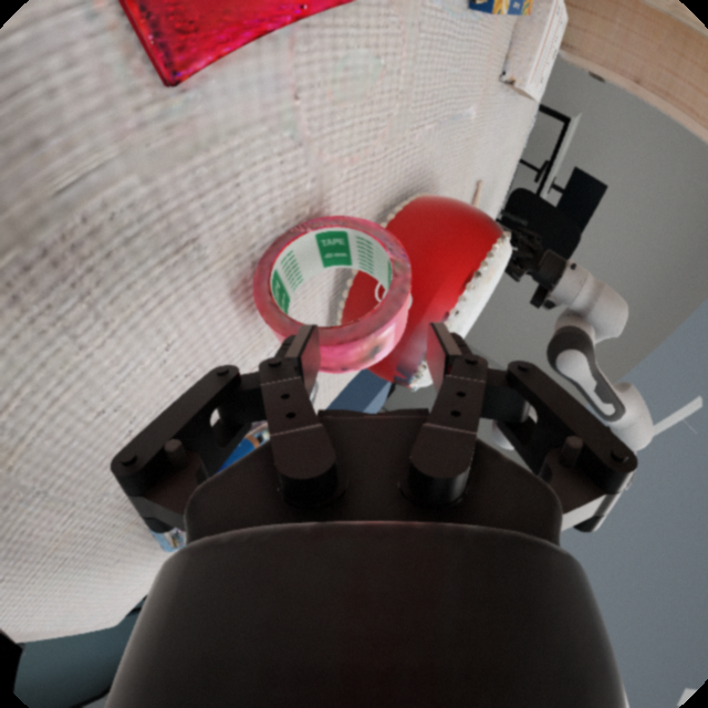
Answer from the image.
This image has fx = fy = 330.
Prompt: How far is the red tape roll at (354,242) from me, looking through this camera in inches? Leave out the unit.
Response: 9.2

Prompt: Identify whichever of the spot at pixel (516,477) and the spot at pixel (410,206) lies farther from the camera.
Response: spot at pixel (410,206)

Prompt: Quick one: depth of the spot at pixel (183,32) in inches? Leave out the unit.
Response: 2.8

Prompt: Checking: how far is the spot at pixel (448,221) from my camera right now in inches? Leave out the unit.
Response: 11.5

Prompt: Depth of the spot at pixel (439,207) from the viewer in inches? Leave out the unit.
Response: 12.0

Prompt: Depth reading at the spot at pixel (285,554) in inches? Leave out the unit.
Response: 1.0

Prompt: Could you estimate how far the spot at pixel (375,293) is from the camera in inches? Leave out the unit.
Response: 11.8

